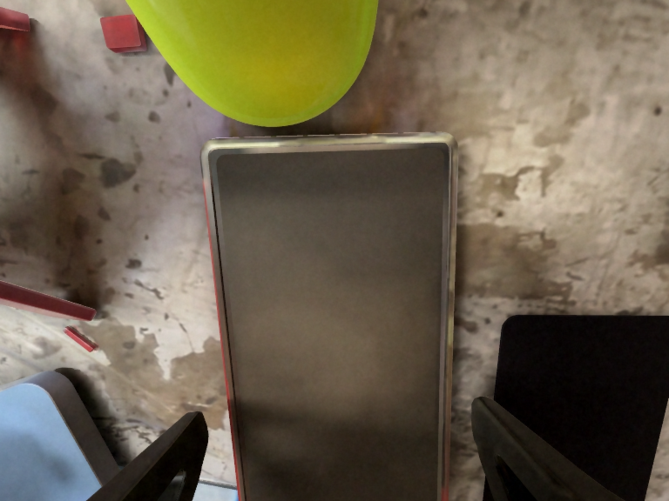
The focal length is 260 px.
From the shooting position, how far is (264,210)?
8.6 centimetres

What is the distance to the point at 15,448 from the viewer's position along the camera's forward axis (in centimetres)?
11.0

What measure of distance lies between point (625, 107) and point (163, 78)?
167mm

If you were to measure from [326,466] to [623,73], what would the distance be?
0.181 metres

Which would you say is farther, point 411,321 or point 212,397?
point 212,397

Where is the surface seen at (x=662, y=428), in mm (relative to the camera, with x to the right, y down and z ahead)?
(143, 78, 114)

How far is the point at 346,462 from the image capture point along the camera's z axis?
10.3cm

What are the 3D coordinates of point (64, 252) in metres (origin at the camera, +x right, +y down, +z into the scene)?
(-0.111, 0.001, 0.108)

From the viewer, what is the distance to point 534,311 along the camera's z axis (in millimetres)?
107

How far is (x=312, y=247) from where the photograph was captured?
0.089 metres

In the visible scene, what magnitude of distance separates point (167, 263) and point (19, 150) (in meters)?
0.070

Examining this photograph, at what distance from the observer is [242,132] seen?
3.87 inches

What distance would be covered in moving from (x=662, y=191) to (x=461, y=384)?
0.347ft

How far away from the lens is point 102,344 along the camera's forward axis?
0.114 meters

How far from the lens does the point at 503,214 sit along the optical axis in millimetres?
101
